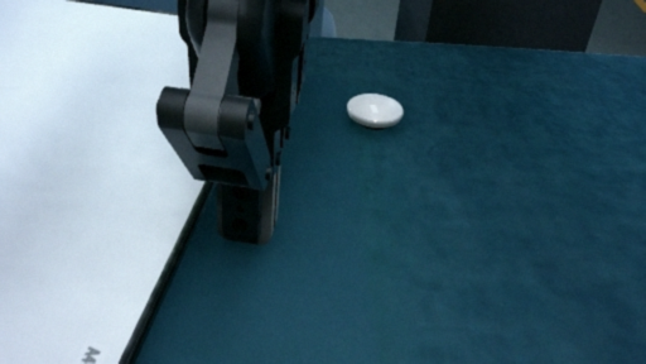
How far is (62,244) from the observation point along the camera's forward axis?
0.873ft

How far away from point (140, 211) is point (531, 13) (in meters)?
0.413

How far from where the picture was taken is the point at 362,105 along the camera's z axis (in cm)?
36.1

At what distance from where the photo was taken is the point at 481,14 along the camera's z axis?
1.902ft

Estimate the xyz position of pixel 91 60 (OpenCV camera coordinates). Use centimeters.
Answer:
(-12.7, -6.7, 38.7)

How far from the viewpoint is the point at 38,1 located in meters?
0.443

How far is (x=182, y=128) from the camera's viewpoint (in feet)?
0.622

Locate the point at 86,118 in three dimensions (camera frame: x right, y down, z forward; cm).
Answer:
(-11.4, -3.1, 33.9)

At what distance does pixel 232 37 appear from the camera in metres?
0.194

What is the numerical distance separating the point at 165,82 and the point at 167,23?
76 millimetres

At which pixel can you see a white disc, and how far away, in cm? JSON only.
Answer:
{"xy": [361, 111], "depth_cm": 35.8}

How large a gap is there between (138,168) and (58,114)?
0.061 metres

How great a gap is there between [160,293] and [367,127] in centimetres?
15.4

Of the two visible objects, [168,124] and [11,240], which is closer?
[168,124]

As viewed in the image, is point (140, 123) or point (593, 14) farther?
point (593, 14)

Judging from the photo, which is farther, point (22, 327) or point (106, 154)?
point (106, 154)

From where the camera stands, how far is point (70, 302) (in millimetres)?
243

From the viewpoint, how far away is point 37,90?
0.356m
